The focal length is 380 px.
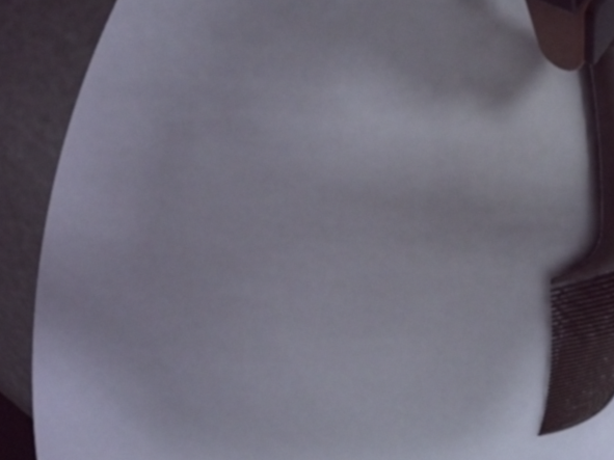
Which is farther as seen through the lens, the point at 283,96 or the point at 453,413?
the point at 453,413

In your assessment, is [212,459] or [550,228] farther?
[212,459]

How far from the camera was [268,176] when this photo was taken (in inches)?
4.83

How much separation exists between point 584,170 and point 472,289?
64mm

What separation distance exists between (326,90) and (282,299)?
0.073 m

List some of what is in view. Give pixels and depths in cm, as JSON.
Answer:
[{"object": "dark brown comb", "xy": [590, 358], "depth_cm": 13.5}]

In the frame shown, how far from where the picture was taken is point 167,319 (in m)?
0.140

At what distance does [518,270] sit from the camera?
0.129 m

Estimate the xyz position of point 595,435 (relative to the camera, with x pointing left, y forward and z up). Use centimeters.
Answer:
(-16.9, 15.9, -12.6)

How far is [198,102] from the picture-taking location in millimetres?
117

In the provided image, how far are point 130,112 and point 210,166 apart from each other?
35 mm

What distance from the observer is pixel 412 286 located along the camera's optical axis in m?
0.132

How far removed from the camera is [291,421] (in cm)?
15.3

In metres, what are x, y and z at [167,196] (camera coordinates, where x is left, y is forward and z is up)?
(0.048, 0.126, 0.011)

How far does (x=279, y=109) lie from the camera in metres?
0.117

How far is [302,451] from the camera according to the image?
0.158 m

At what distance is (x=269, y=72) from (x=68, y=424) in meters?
0.204
